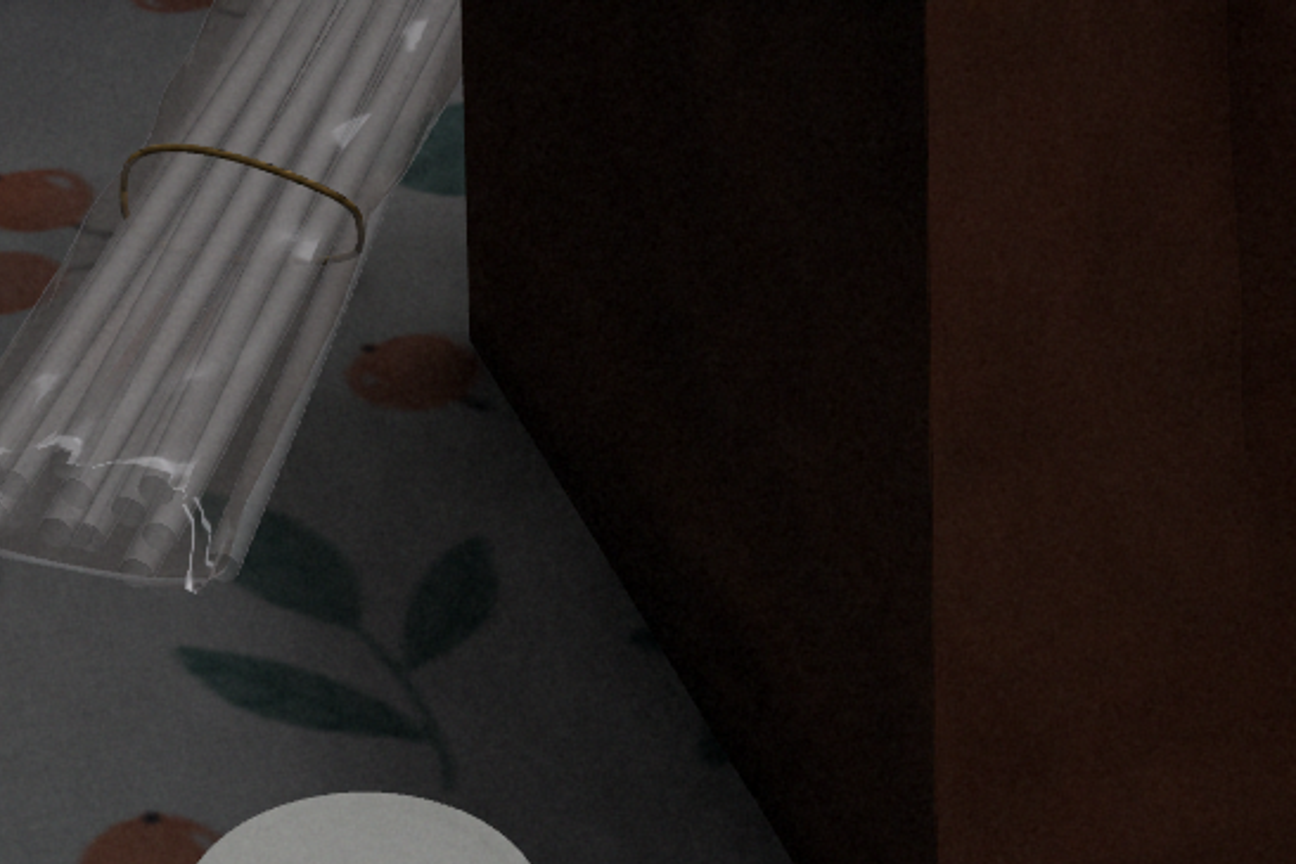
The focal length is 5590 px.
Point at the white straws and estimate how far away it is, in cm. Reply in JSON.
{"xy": [223, 271], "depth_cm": 99.5}
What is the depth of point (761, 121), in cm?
81.5
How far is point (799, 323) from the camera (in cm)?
82.4
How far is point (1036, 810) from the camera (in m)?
0.833
